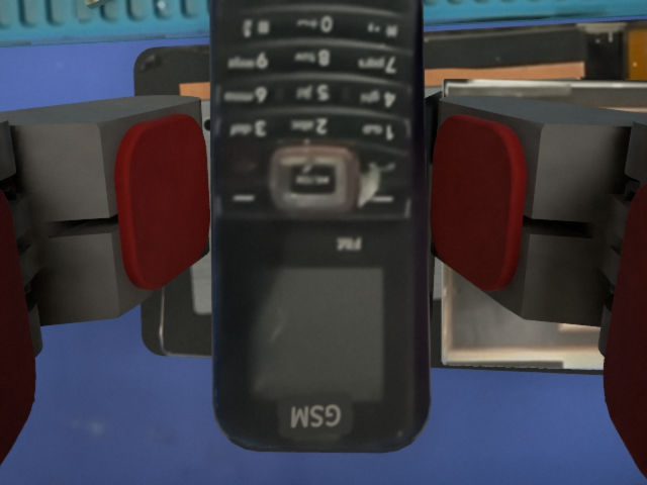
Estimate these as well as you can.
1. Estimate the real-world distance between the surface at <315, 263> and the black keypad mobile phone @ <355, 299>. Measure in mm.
12 millimetres
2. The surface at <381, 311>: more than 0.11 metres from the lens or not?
Yep
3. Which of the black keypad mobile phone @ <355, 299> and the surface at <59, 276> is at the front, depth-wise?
The surface at <59, 276>
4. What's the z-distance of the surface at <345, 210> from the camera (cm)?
14.1 centimetres
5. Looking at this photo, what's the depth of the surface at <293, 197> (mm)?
141 millimetres
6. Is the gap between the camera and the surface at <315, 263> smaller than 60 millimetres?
Nope
